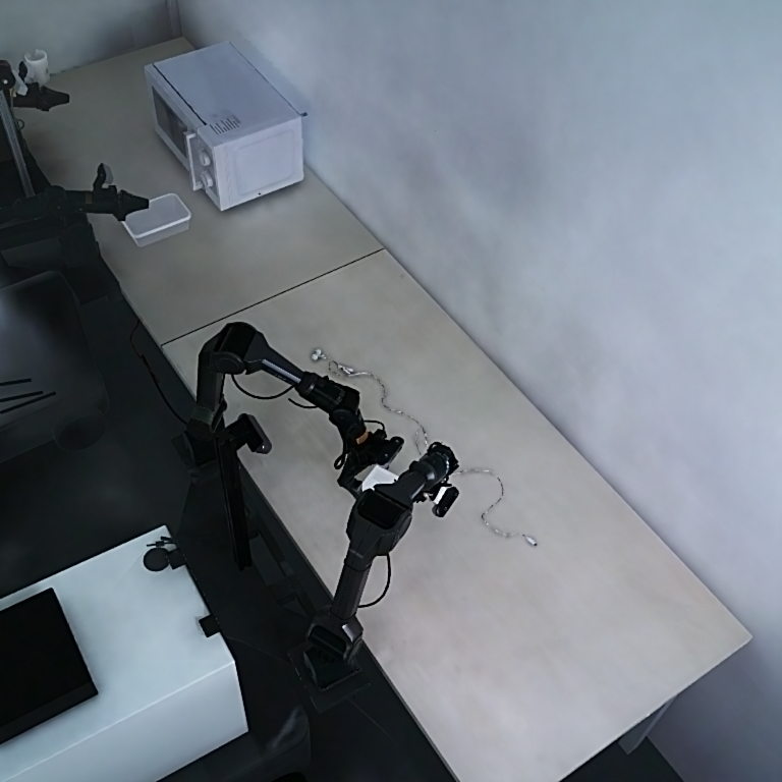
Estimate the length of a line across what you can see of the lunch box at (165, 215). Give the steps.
Real size ≈ 18.1 cm
Opposite edges: (127, 230), (187, 207)
Size in the image = √((187 - 127)² + (230 - 207)²) = 64 px
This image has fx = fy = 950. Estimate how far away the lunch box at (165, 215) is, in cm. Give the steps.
Depth = focal length · real size / size in the image = 950 · 18.1 / 64 = 268.7 cm
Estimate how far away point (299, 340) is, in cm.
248.0
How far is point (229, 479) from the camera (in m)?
1.776
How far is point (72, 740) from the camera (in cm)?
183.5
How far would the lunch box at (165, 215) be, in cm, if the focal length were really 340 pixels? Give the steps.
Depth = focal length · real size / size in the image = 340 · 18.1 / 64 = 96.2 cm
